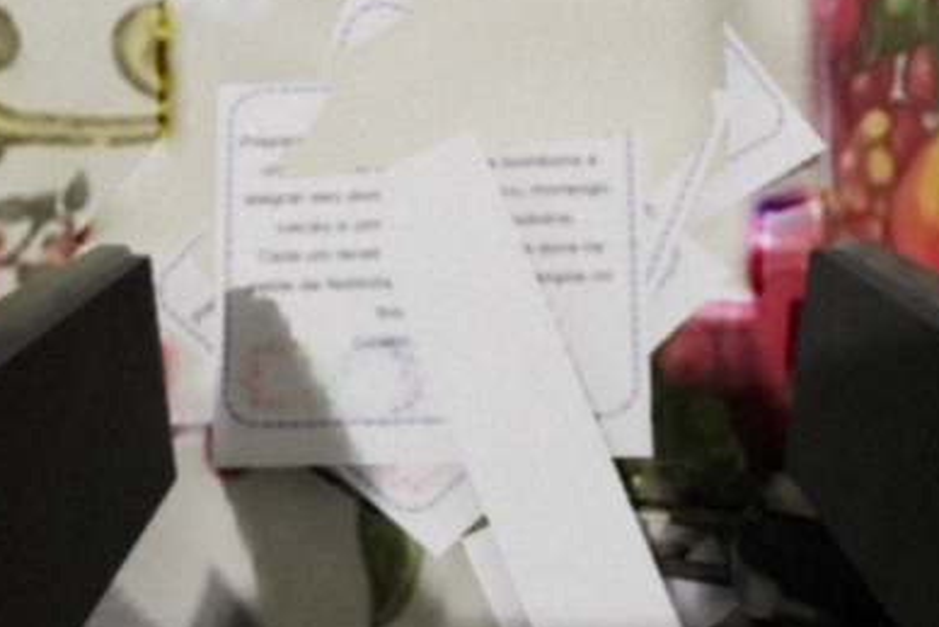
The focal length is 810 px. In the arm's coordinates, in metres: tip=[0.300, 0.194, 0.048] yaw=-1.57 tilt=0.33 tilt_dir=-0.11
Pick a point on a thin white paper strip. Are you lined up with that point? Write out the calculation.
Thin white paper strip: at (594, 553)
Spot straight below the gripper: (476, 354)
Gap right in the image ≈ 0.015 m
Gap up in the image ≈ -0.027 m
Image right, in the arm's axes = (cos(yaw), sin(yaw)) = (cos(-1.57), sin(-1.57)) = (0.001, -1.000)
Image up, in the arm's axes = (-sin(yaw), cos(yaw)) = (1.000, 0.001)
Move = gap right × image right + gap up × image up = 0.015 × (0.001, -1.000) + (-0.027) × (1.000, 0.001) = (-0.027, -0.015) m
Goal = tip + move = (0.300, 0.194) + (-0.027, -0.015) = (0.273, 0.179) m
Distance to move = √((-0.027)² + (-0.015)²) = 0.031 m
Lined up (within 0.02 m)? 0.031 ≥ 0.02, so no
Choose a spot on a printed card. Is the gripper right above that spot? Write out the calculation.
Printed card: at (306, 252)
Spot straight below the gripper: (476, 354)
Gap right in the image ≈ -0.025 m
Gap up in the image ≈ 0.015 m
Image right, in the arm's axes = (cos(yaw), sin(yaw)) = (cos(-1.57), sin(-1.57)) = (0.001, -1.000)
Image up, in the arm's axes = (-sin(yaw), cos(yaw)) = (1.000, 0.001)
Move = gap right × image right + gap up × image up = -0.025 × (0.001, -1.000) + 0.015 × (1.000, 0.001) = (0.015, 0.025) m
Goal = tip + move = (0.300, 0.194) + (0.015, 0.025) = (0.315, 0.219) m
Distance to move = √(0.015² + 0.025²) = 0.029 m
Lined up (within 0.02 m)? 0.029 ≥ 0.02, so no
